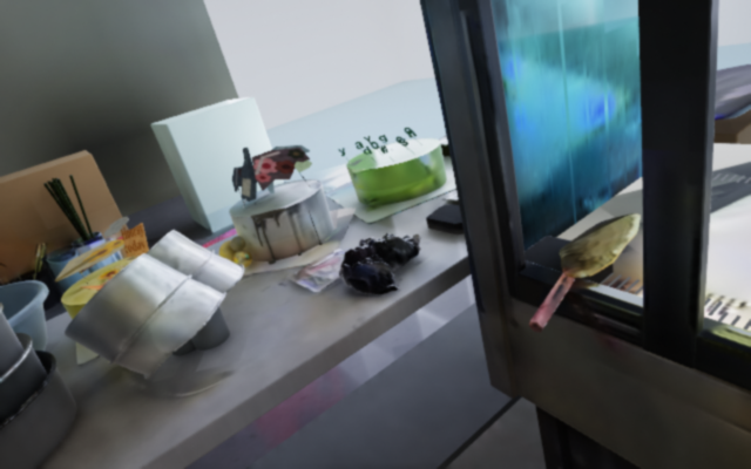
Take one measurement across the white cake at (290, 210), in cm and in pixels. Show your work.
Actual size ~ 26.5 cm
Edge pixels: (280, 270), (302, 145)
Size in the image = sqrt((302 - 280)**2 + (270 - 145)**2) = 127 px
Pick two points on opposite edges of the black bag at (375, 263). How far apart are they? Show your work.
Actual size ~ 10.5 cm
Edge pixels: (341, 263), (407, 263)
Size in the image = 407 - 341 = 66 px
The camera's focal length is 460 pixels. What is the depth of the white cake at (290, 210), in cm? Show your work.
Depth = focal length * actual size / size in the image = 460 * 26.5 / 127 = 96.0 cm
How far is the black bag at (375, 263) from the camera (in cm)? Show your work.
Depth = focal length * actual size / size in the image = 460 * 10.5 / 66 = 73.2 cm
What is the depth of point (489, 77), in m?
0.554
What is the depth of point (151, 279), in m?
0.588
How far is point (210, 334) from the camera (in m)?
0.665
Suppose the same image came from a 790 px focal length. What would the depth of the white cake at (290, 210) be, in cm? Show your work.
Depth = focal length * actual size / size in the image = 790 * 26.5 / 127 = 164.8 cm
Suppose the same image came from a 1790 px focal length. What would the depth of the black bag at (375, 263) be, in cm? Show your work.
Depth = focal length * actual size / size in the image = 1790 * 10.5 / 66 = 284.8 cm
